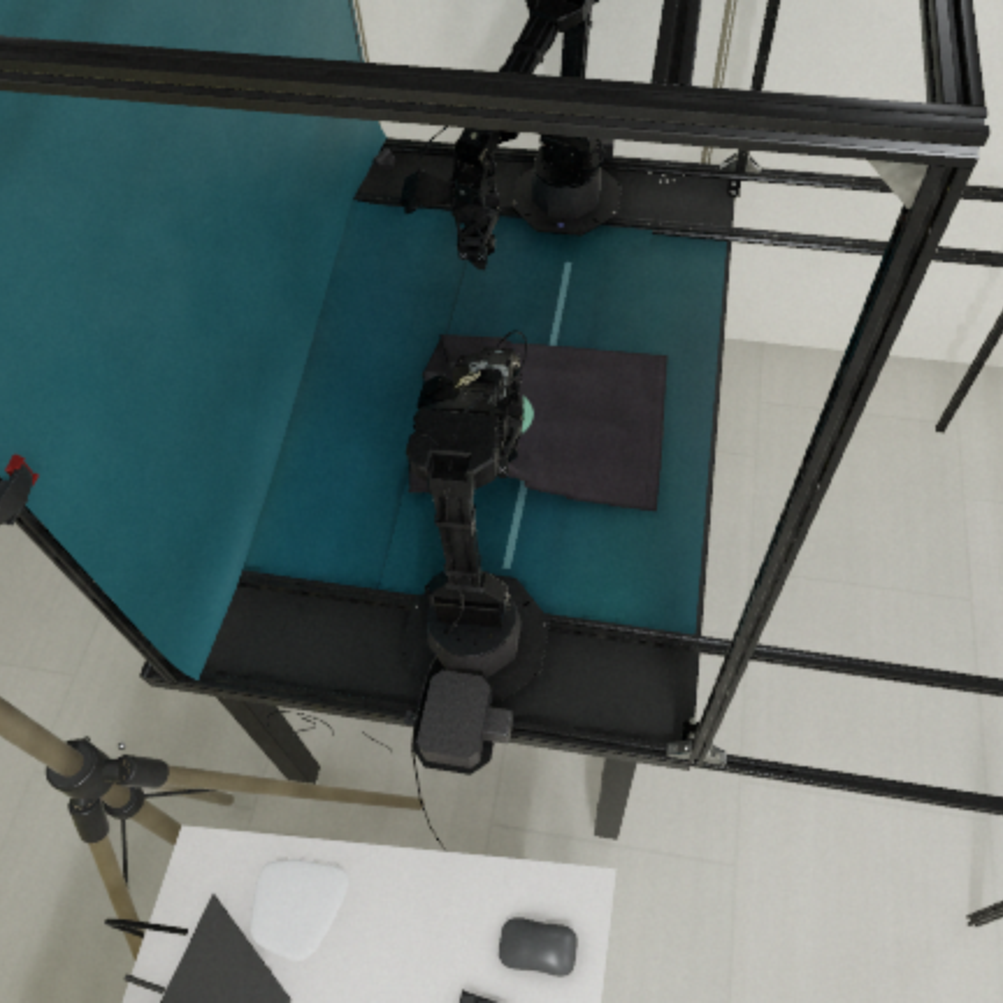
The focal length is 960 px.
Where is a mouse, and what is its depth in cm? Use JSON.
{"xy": [537, 948], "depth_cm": 118.7}
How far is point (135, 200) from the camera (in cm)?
112.1
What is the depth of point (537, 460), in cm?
156.4
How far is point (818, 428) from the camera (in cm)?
66.1
